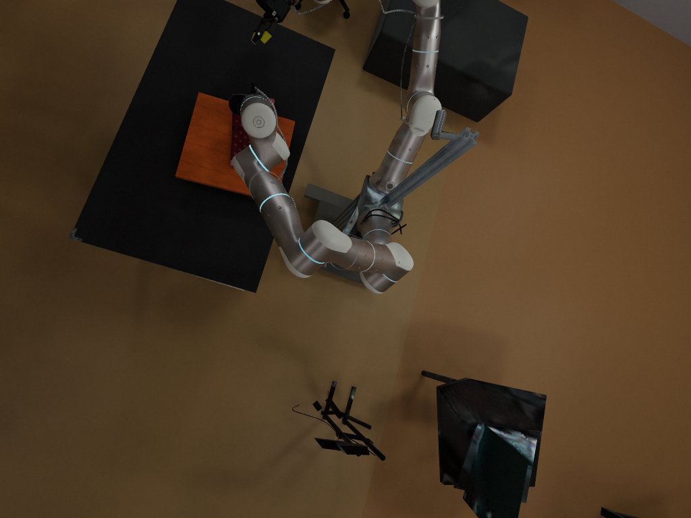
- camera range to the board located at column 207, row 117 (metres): 1.5
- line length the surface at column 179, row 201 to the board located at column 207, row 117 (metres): 0.4
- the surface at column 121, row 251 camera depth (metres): 1.4
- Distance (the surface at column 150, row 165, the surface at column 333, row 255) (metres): 0.9
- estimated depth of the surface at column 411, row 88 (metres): 1.6
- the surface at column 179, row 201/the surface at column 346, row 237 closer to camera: surface at column 346, row 237
